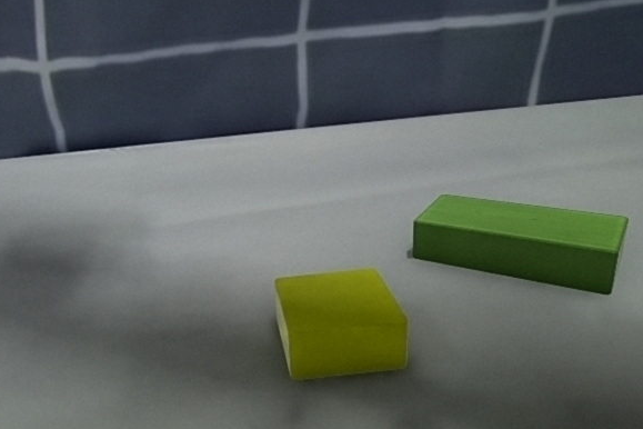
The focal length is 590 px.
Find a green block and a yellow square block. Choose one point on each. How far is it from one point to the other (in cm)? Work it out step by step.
Green block: pixel (489, 226), depth ~ 19.2 cm
Yellow square block: pixel (354, 315), depth ~ 14.9 cm
Gap across the image ~ 5.7 cm
Depth gap = 19.2 - 14.9 = 4.3 cm
Total distance = sqrt(gap across the image**2 + depth gap**2) = sqrt(5.7**2 + 4.3**2) = 7.1 cm
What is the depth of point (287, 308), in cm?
15.5
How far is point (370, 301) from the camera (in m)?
0.15
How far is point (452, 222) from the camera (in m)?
0.20
